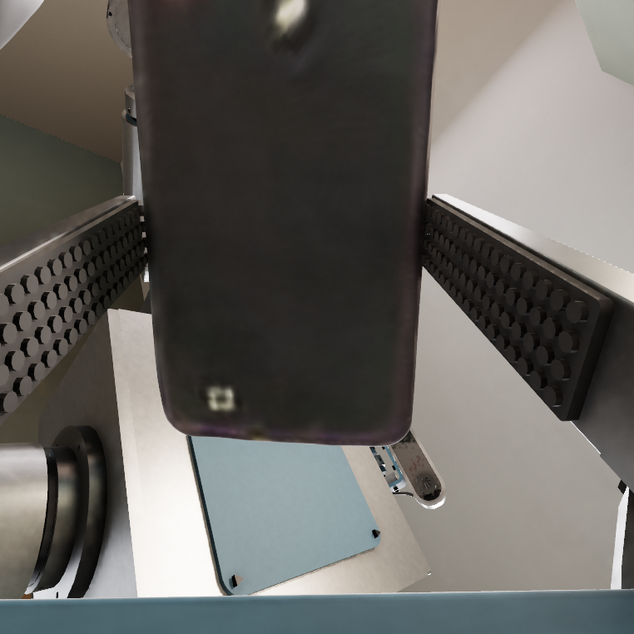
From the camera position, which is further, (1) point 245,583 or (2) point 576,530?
(2) point 576,530

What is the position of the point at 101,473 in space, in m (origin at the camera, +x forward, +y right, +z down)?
(0.289, -0.152, 0.108)

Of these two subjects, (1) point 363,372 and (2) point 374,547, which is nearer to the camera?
(1) point 363,372

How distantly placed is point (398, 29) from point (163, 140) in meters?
0.069

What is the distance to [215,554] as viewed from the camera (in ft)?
0.913

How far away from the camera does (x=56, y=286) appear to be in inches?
2.82

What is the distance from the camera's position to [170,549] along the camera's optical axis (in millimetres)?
263

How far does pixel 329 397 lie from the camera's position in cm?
13.5

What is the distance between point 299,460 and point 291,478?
0.022m

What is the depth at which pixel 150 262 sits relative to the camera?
11.7cm

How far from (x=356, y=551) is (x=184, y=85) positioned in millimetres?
367

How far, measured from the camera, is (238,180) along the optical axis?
110 mm

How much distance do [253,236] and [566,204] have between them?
174.7 cm

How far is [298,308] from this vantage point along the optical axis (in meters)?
0.124

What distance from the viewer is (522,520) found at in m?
1.511

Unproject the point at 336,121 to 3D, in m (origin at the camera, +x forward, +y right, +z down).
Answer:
(0.107, 0.005, -0.054)

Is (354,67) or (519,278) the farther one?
(354,67)
